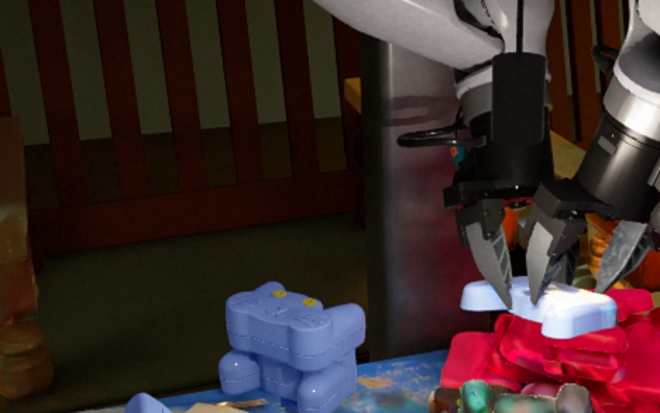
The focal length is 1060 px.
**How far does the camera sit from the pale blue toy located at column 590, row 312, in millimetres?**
approx. 796 mm

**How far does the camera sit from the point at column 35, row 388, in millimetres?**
approx. 1448 mm

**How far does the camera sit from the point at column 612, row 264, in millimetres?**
approx. 844 mm

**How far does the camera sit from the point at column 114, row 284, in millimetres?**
approx. 1773 mm

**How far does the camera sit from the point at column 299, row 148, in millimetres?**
approx. 1962 mm

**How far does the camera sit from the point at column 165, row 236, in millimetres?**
approx. 1924 mm

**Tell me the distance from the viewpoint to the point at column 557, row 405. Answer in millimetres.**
approx. 931 mm

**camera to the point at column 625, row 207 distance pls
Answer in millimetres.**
approx. 761 mm

